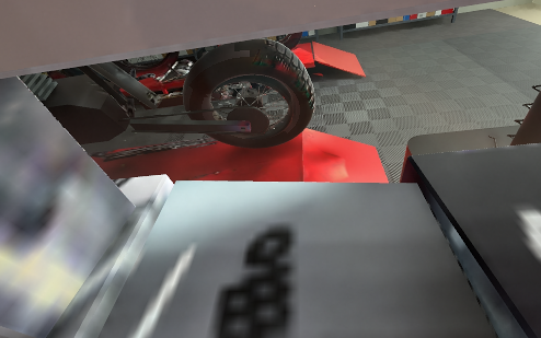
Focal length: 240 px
how far past the surface at 219,298 is the surface at 223,212, depth-wise
Reply in plain English. Answer: Approximately 2.1 cm.
Let me know the depth of the surface at 73,229. Reply in plain English. Answer: It's roughly 6.8 cm from the lens.
Distance from the surface at 223,212 to the surface at 294,243? Reply in plain English. Answer: That's roughly 2.7 cm.
Which has the larger depth value, the surface at 320,19 or the surface at 294,243? Reply in plain English. Answer: The surface at 294,243 lies farther out.
camera to the surface at 112,270 distance pls
Reply in plain English. Answer: About 7.2 cm from the camera.
Are the camera and the surface at 49,130 separated by more than 10 cm? (Y/N) Answer: N.
